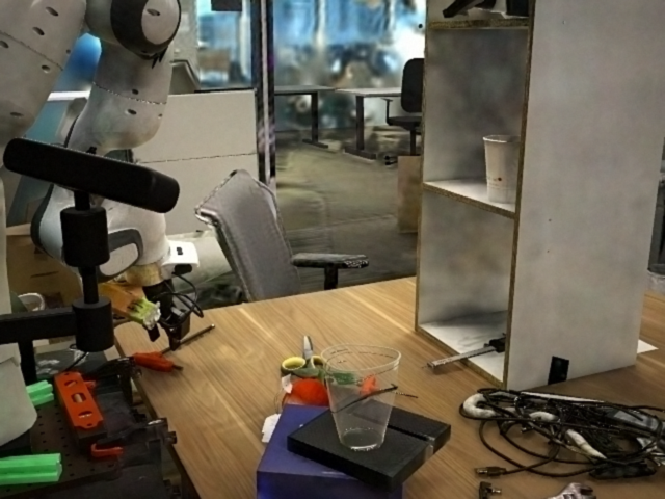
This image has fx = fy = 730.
I want to know how far the orange spirit level at (74, 394) is from the camera. Give it in cm. Round it. 109 cm.
I want to know how far the digital caliper at (493, 345) is from the camera. Give it in cm. Round it. 138 cm.
I want to know how far the clear cup at (350, 398) is from the camera. Give it in cm. Round it. 87 cm.
I want to know how far the black rectangular slab at (391, 469) is from the camera. Give it in cm. Round it. 85 cm.
I want to know how far the surface at (472, 191) is from the camera. Give it in cm. Round it. 133 cm.
I want to know how far the surface at (490, 78) is from the camera. Give it in cm. Round it. 142 cm.
How far is the surface at (626, 70) from where the picture was taken in cm? Round it. 117 cm.
How far back from the lens is the surface at (431, 355) in cm? Round it. 140 cm.
